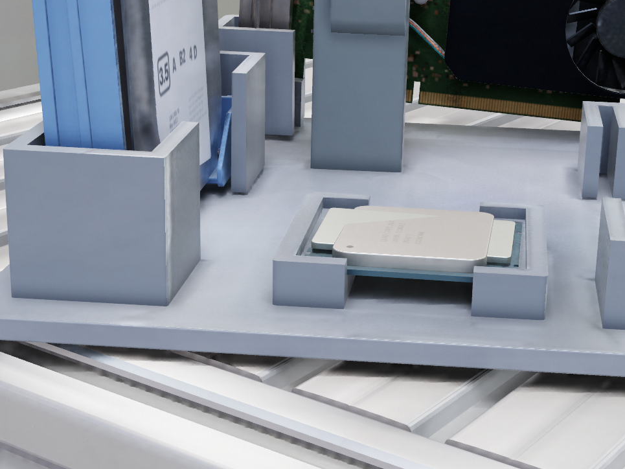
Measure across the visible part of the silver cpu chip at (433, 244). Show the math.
Actual size ≈ 5.2 cm
Edges: (313, 237), (519, 250)
Size in pixels = √((519 - 313)² + (250 - 237)²) = 206 px
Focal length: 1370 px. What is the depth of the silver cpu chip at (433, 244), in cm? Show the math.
Distance from the camera = focal length · actual size / size in pixels = 1370 · 5.2 / 206 = 34.6 cm
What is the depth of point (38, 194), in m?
0.317
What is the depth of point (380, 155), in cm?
44.6
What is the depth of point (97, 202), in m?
0.316
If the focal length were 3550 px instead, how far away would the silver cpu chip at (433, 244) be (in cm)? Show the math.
Distance from the camera = focal length · actual size / size in pixels = 3550 · 5.2 / 206 = 89.6 cm
